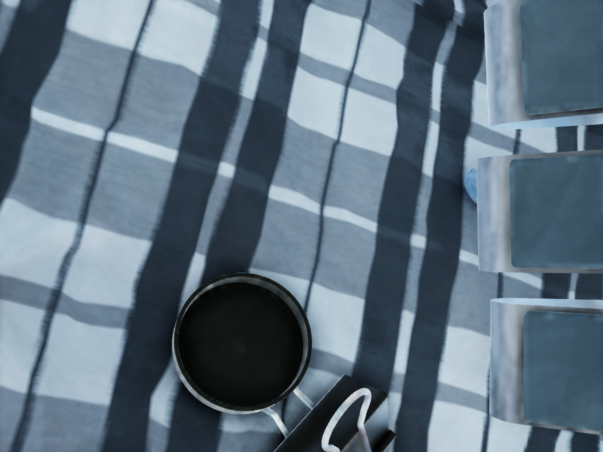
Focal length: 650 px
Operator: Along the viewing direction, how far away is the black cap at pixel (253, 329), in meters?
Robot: I'd say 0.158 m.
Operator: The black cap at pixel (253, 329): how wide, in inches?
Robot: Approximately 1.3 in.
